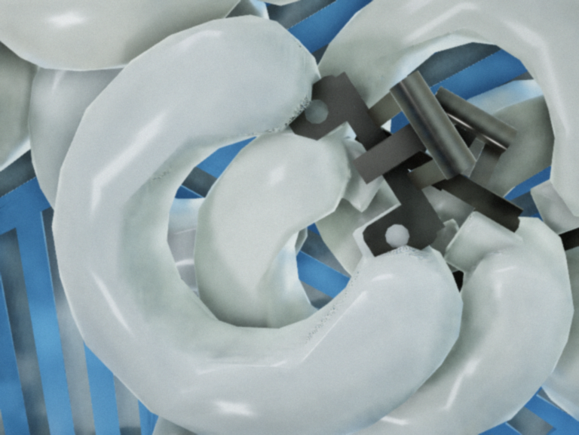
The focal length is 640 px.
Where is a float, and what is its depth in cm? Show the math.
Location: (120, 248)
Edges: (54, 209), (430, 244)
Span in the image = sqrt((430 - 54)^2 + (244 - 209)^2) = 378 px
Actual span ≈ 3.7 cm
Depth = focal length * actual span / span in the image = 640 * 3.7 / 378 = 6.3 cm
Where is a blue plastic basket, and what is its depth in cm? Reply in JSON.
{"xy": [21, 212], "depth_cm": 10.0}
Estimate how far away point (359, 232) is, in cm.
6.4
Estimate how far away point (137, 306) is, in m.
0.063
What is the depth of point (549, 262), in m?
0.063
